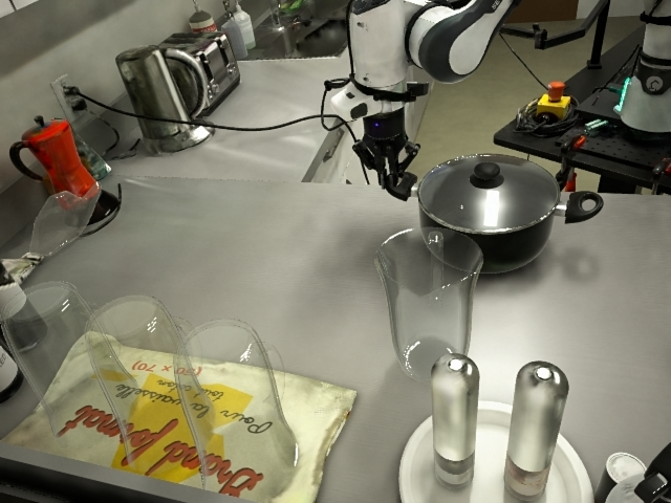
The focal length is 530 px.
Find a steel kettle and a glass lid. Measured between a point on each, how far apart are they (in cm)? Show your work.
Steel kettle: at (143, 75), depth ≈ 135.0 cm
Glass lid: at (471, 198), depth ≈ 90.8 cm
Gap in the image plane ≈ 81.1 cm
Depth gap = 135.0 - 90.8 = 44.2 cm
Straight-line distance = sqrt(gap in the image plane^2 + depth gap^2) = sqrt(81.1^2 + 44.2^2) = 92.4 cm
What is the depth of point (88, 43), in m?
1.464
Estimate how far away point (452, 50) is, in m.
0.772
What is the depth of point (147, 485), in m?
0.616
